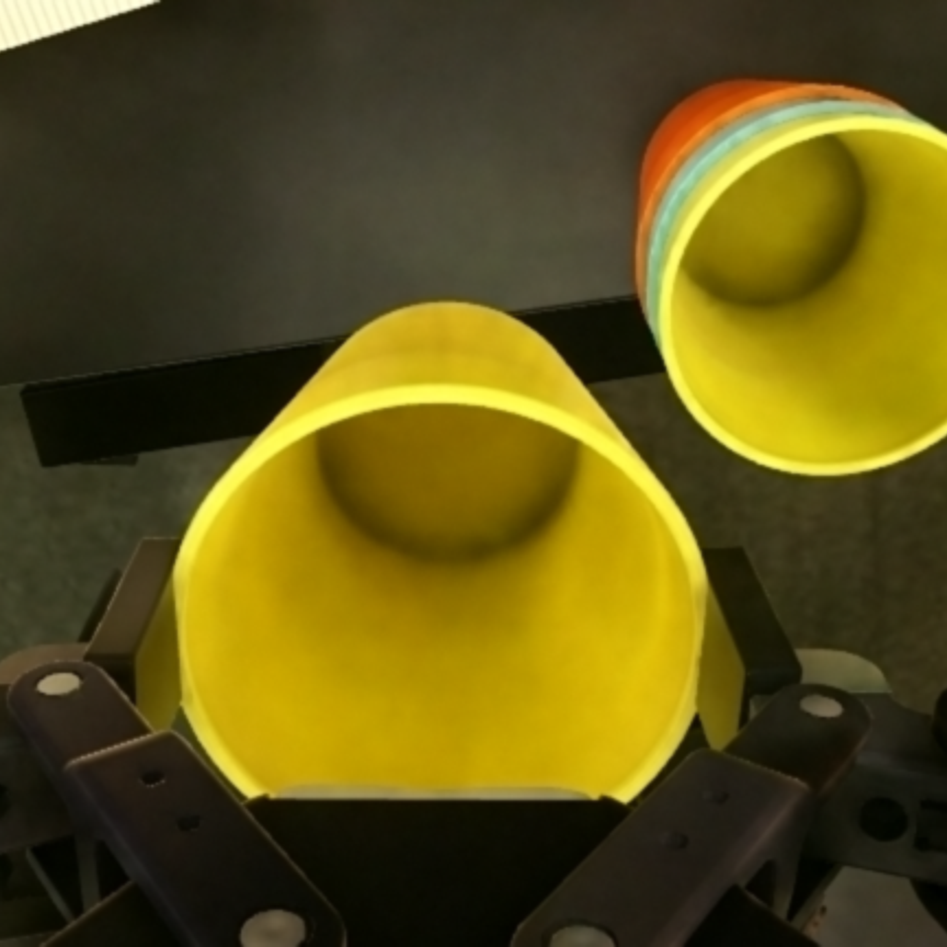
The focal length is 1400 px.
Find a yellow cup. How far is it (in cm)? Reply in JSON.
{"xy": [496, 516], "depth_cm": 28.2}
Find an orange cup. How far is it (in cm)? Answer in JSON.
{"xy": [674, 154], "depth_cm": 32.4}
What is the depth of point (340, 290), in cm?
42.0
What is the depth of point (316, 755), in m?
0.225
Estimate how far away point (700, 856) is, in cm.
13.2
